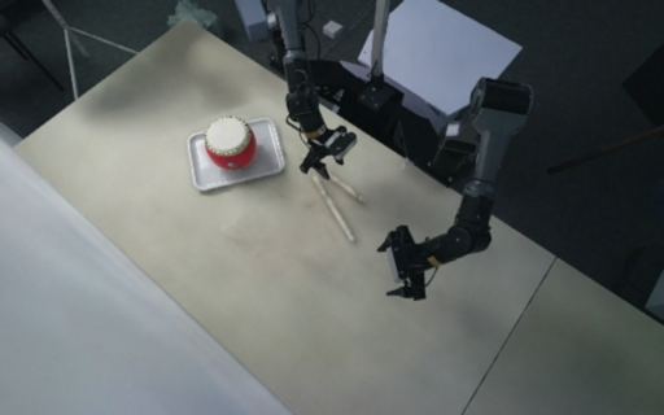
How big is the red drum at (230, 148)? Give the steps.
Physical size ≈ 14.6 cm
Opposite edges: (230, 116), (230, 170)
Size in pixels = 170 − 116 = 54 px
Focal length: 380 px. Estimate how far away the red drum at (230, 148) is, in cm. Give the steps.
Depth = focal length × physical size / size in pixels = 380 × 14.6 / 54 = 102.7 cm
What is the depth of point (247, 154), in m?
1.040
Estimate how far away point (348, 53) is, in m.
2.282
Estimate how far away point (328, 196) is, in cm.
106.3
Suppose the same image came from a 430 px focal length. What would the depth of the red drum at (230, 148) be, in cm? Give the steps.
Depth = focal length × physical size / size in pixels = 430 × 14.6 / 54 = 116.3 cm
